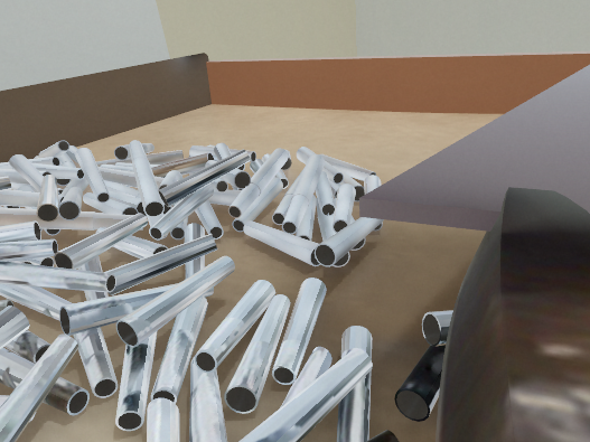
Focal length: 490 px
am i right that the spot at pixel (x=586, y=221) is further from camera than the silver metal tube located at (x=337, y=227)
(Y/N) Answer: N
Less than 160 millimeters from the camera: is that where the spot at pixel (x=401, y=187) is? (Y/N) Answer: Y
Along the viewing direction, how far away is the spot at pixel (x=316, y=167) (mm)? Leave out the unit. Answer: 228
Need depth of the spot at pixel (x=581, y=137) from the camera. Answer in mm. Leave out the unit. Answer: 124
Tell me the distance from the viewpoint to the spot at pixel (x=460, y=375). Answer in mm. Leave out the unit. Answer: 70
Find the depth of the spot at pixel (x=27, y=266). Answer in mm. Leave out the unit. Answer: 166
